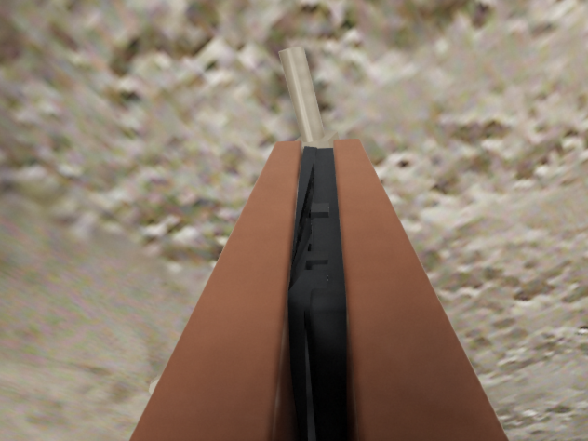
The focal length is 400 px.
camera to the surface at x=305, y=299 longer than camera to the beige-grey bolt at x=306, y=104? True or false?
Answer: False.
Could you work out the distance between the surface at x=302, y=95 and the beige-grey bolt at x=306, y=104?
Answer: ~0.2 centimetres.
Tell me how far into the scene the surface at x=302, y=95 sits, measured from the camera.
Answer: ~9.3 centimetres.
What distance is the surface at x=379, y=424 from the camera at?
Answer: ~2.2 centimetres.
How far off is the surface at x=392, y=407 from the surface at x=399, y=269?
Answer: ~1.3 centimetres.
